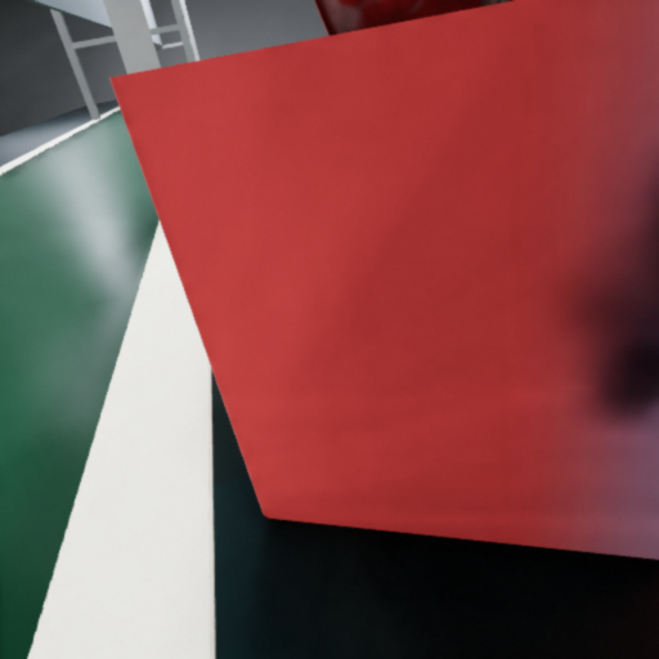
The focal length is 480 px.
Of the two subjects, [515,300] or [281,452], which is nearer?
[515,300]

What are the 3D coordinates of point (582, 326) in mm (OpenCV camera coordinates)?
(52, -1, 100)

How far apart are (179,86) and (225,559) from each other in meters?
0.135

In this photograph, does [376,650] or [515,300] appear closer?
[515,300]

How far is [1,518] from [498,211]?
20.7cm

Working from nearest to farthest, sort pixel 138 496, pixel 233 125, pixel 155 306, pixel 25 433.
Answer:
1. pixel 233 125
2. pixel 138 496
3. pixel 25 433
4. pixel 155 306

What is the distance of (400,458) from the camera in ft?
0.435

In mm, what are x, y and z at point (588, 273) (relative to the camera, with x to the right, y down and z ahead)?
(50, -11, 94)

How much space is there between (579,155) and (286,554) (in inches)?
5.32

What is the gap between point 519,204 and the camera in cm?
9.0

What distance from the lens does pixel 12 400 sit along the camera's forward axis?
256 millimetres

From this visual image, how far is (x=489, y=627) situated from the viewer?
125mm

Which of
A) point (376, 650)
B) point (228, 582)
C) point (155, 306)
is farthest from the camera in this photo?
point (155, 306)

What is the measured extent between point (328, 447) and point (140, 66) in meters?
0.473

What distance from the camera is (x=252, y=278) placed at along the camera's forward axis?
0.369ft

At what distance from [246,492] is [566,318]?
0.416 feet

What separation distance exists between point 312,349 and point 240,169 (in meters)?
0.045

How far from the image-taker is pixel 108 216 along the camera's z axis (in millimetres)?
566

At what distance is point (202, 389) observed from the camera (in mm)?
233

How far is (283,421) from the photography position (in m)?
0.136

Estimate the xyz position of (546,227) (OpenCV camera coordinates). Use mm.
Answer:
(41, -19, 91)

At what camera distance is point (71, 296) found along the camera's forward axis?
370 mm
